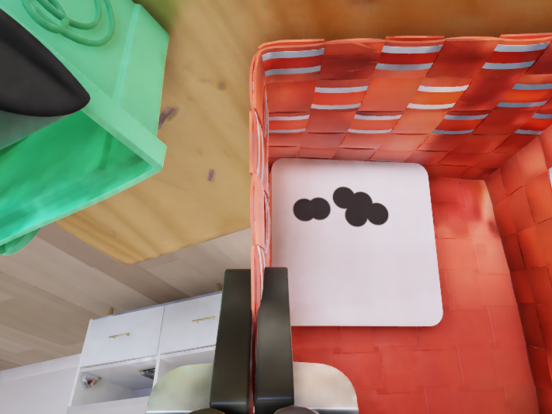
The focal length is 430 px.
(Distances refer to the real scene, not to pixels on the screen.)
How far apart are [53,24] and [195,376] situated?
8.5 cm

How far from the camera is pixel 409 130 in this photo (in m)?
0.162

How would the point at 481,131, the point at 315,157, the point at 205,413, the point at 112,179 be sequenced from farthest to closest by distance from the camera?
the point at 315,157, the point at 481,131, the point at 112,179, the point at 205,413

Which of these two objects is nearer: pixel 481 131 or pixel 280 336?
pixel 280 336

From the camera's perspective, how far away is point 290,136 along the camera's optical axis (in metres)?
0.162

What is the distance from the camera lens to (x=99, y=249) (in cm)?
25.8

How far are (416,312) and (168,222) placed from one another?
0.450 ft

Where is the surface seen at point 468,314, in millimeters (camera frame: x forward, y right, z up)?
(186, 84, -47)

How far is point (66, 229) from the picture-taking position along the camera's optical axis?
0.240m

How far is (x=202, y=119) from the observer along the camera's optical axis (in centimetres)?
17.7

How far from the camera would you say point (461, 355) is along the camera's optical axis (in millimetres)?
181

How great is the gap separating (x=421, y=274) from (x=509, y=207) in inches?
2.14

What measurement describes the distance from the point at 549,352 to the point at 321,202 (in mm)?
110

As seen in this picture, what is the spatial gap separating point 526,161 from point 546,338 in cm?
7.3

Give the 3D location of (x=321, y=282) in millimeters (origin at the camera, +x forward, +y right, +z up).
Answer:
(171, 18, -30)

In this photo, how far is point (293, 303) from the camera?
167mm

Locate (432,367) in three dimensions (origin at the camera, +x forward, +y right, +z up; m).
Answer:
(0.178, 0.065, -0.067)

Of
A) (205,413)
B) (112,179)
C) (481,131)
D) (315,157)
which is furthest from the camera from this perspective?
(315,157)

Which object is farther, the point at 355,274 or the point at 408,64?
the point at 355,274

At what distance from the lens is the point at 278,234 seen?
174 mm

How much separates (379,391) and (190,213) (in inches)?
4.99

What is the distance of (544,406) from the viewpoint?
0.176m
